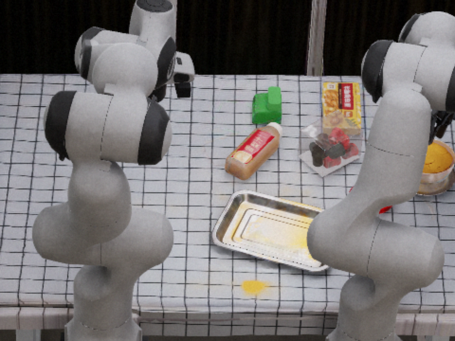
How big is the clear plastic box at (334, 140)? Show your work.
True span: about 14.4 cm
Edges: (300, 158), (360, 128)
Span in pixels = sqrt((360 - 300)^2 + (158 - 128)^2) = 67 px
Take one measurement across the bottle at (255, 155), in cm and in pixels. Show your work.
True span: about 6.4 cm
Edges: (242, 142), (263, 163)
Span in pixels = sqrt((263 - 242)^2 + (163 - 142)^2) = 30 px
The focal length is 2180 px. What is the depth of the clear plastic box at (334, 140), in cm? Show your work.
Depth = focal length * true span / span in pixels = 2180 * 14.4 / 67 = 468.5 cm
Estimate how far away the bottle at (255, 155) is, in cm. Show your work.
Depth = focal length * true span / span in pixels = 2180 * 6.4 / 30 = 465.1 cm
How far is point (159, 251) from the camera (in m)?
3.947
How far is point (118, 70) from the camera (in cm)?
372.3
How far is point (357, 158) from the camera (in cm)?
470.1
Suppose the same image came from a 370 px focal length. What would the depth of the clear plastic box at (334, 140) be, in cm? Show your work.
Depth = focal length * true span / span in pixels = 370 * 14.4 / 67 = 79.5 cm
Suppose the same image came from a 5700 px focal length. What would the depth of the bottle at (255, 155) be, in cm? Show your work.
Depth = focal length * true span / span in pixels = 5700 * 6.4 / 30 = 1216.0 cm
